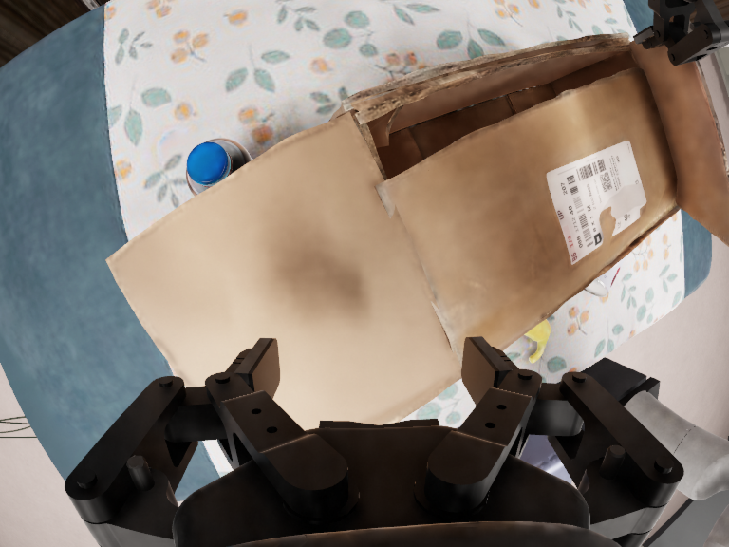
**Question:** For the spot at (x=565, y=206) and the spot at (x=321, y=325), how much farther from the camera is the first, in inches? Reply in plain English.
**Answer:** Estimated 1.5 inches.

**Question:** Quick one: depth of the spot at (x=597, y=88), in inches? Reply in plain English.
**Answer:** It's roughly 8.9 inches from the lens.

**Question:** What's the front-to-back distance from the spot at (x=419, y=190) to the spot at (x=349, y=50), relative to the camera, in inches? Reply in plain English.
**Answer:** Approximately 5.7 inches.

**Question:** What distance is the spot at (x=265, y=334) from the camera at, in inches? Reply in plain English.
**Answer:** 7.3 inches or so.

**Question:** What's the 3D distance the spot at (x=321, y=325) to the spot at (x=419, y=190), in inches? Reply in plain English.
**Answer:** Estimated: 3.8 inches.

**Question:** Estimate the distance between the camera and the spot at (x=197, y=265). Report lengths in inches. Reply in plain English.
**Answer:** I'd estimate 6.9 inches.

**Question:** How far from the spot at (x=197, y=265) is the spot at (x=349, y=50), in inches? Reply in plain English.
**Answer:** Around 12.4 inches.

